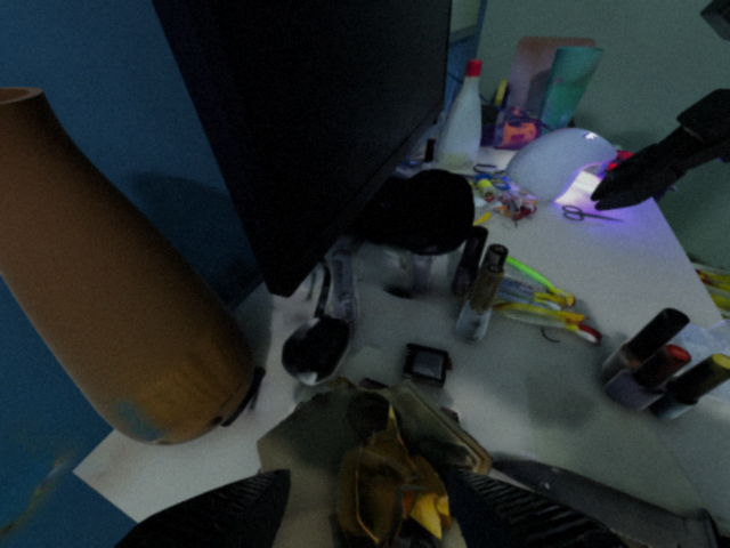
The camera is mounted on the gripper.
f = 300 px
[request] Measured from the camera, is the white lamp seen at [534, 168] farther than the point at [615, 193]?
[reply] Yes.
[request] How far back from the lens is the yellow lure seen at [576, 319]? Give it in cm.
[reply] Roughly 31.4 centimeters.
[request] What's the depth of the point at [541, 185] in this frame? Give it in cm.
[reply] Roughly 52.0 centimeters.
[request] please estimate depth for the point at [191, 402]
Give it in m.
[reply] Roughly 0.197 meters.
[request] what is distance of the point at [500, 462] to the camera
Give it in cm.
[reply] Roughly 21.6 centimeters.
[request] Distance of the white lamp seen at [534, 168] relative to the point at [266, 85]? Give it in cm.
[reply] Roughly 51.5 centimeters.
